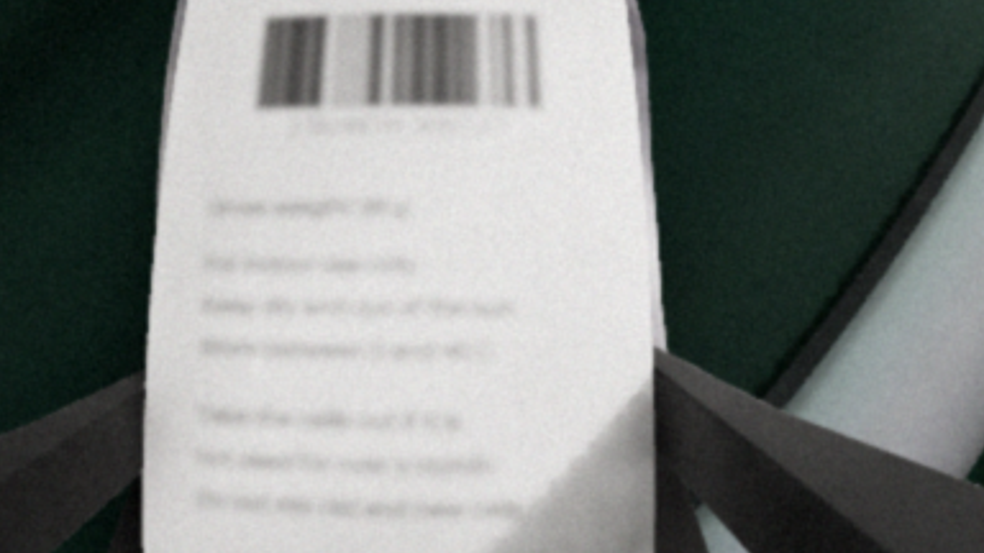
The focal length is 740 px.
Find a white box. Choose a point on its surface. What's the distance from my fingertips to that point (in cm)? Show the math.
Where the fingertips would meet: at (404, 387), depth ≈ 10.4 cm
White box: at (393, 190), depth ≈ 8.8 cm
Forward = object depth − fingertip depth = 8.8 − 10.4 = -1.6 cm
Right of the fingertips ≈ 0.0 cm
Down from the fingertips ≈ -2.7 cm
Straight-line distance = √(forward² + right² + down²) = √((-1.6)² + 0.0² + (-2.7)²) = 3.1 cm
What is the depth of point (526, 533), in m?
0.079
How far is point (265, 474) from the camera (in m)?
0.080
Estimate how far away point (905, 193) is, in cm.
14.2
